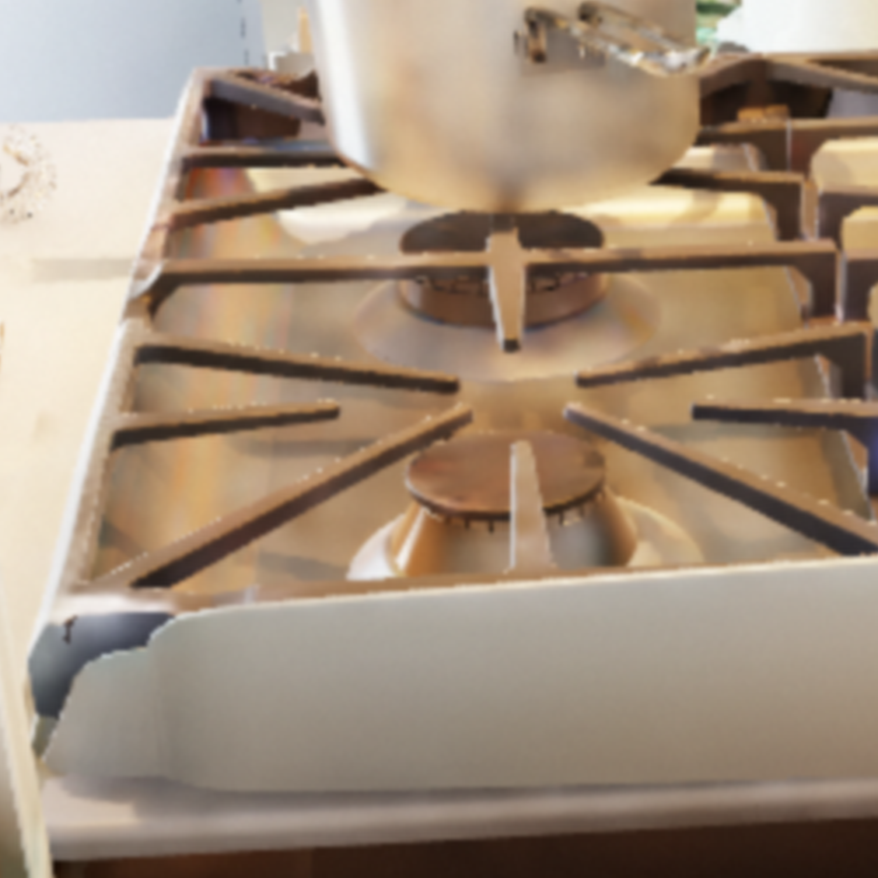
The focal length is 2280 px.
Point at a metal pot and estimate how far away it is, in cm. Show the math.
Pixel: (543, 8)
Edges: (312, 42), (695, 23)
Span in pixels = √((695 − 312)² + (42 − 23)²) = 383 px
Physical span ≈ 15.5 cm
Distance = focal length × physical span / span in pixels = 2280 × 15.5 / 383 = 92.3 cm
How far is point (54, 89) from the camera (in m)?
2.242
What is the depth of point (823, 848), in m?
0.706
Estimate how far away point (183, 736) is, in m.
0.647
